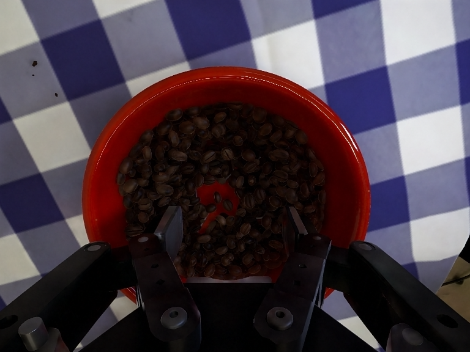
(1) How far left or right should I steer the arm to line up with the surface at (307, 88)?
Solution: 0.051 m to the right
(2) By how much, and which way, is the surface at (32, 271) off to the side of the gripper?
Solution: 0.169 m to the left
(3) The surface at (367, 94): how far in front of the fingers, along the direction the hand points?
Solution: 0.041 m
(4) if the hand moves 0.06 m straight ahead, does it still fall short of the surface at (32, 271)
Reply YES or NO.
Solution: NO
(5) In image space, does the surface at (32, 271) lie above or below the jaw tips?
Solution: below
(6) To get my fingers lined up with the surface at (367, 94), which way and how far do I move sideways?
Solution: 0.093 m to the right
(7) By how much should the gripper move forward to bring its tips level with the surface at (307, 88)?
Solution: 0.041 m
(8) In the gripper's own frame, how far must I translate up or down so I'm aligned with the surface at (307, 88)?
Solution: 0.077 m up
